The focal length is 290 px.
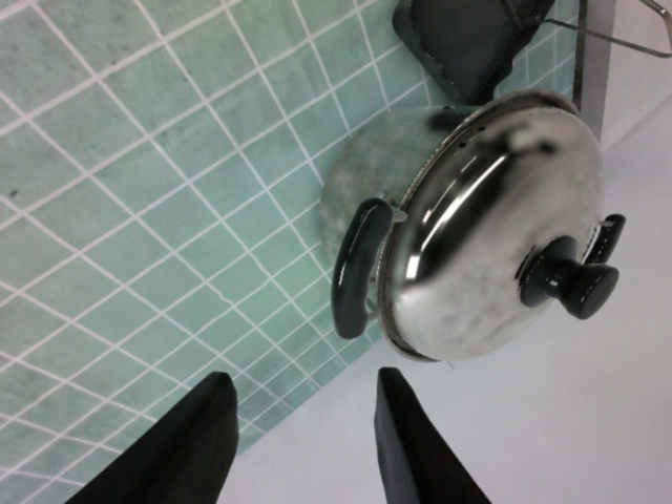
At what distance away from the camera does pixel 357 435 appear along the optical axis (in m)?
0.345

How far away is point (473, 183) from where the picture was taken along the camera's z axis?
156mm

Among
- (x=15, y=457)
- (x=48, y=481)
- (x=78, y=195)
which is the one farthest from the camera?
(x=48, y=481)

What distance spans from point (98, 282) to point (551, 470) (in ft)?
1.377

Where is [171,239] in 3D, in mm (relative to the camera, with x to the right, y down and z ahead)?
(-136, -10, 237)

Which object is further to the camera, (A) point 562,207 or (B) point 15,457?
(B) point 15,457

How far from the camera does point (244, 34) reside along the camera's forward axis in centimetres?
20.2

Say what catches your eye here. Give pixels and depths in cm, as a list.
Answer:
- silver pot [407, 142]: 20.1 cm

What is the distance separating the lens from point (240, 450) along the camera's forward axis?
380 millimetres

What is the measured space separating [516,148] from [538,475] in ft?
0.952

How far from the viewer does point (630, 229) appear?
38.3 cm

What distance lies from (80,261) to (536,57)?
50.1cm

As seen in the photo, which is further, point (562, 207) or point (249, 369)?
point (249, 369)

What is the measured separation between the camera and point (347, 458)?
33.3 centimetres

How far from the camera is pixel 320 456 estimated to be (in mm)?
346

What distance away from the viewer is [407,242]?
170 millimetres

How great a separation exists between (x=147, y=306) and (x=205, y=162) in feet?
0.445

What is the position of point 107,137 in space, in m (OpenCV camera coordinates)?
(-0.154, -0.077, 0.192)
